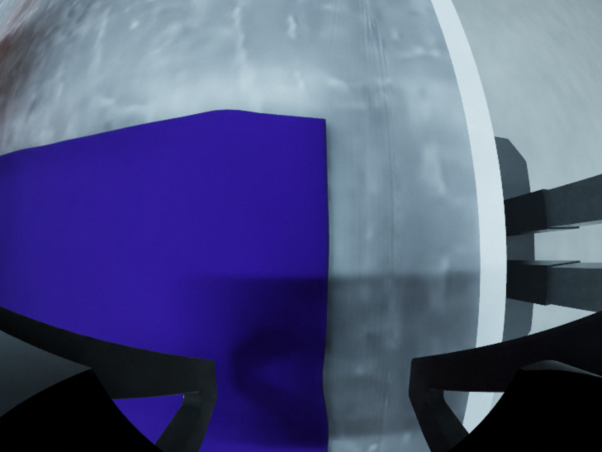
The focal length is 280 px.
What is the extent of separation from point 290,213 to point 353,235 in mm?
24

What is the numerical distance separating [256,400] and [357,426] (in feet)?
0.143

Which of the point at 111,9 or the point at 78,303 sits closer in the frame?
the point at 78,303

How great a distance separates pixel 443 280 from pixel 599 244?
1.585 m

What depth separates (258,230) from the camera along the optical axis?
3.78 inches

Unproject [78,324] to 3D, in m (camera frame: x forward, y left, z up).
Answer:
(0.094, 0.099, -0.044)

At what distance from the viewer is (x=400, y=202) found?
0.335ft

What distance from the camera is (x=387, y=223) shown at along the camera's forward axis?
0.101m

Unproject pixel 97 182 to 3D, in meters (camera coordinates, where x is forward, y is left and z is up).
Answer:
(0.099, 0.087, 0.018)

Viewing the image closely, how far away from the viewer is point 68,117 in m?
0.109

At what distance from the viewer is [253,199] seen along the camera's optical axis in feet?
0.318

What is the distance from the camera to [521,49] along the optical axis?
36.45 inches

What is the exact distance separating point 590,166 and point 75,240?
1764mm

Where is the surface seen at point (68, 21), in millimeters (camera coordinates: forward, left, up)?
(118, 171, 148)

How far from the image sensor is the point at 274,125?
99 mm

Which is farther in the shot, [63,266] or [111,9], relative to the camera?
[111,9]

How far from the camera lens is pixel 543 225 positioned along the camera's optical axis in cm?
25.9

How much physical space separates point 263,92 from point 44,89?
0.151 meters

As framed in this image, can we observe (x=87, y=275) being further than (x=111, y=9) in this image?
No

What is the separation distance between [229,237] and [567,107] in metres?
1.709

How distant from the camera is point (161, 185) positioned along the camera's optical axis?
9.8 centimetres
